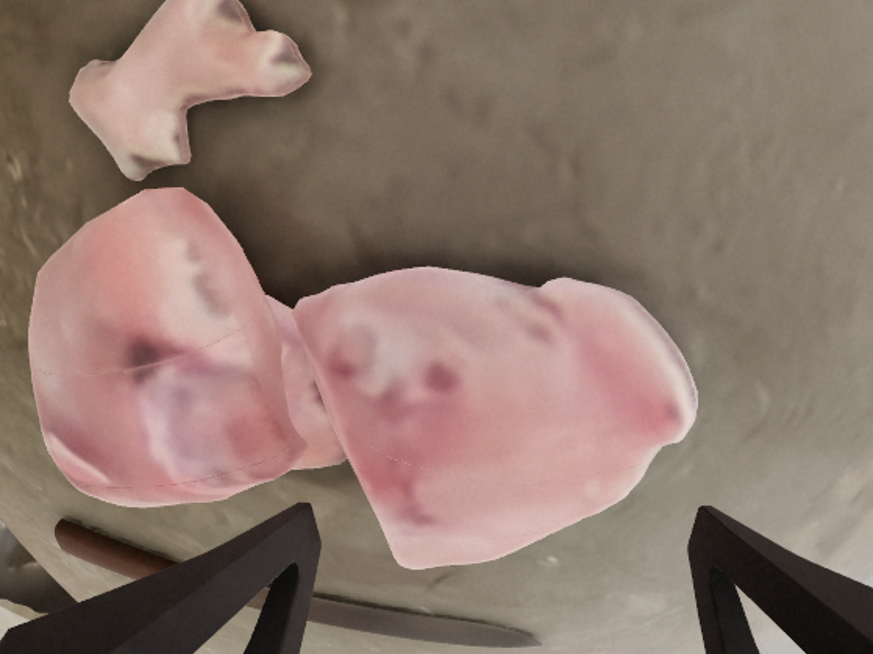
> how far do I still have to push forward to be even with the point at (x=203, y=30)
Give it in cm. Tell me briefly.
1.3 cm from the fingertips.
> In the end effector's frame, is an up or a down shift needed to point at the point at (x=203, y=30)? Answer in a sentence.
Move the gripper up.
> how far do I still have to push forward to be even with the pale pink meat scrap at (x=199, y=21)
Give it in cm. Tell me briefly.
1.2 cm from the fingertips.
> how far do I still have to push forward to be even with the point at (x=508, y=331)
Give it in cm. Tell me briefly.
0.8 cm from the fingertips.
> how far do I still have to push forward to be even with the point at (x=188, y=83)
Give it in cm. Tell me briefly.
1.7 cm from the fingertips.
